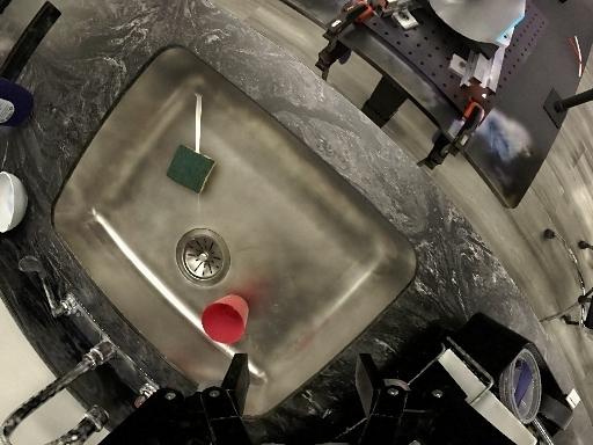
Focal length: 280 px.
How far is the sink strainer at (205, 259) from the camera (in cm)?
56.0
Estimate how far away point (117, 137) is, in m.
0.44
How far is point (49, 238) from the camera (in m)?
0.38
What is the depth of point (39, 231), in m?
0.38
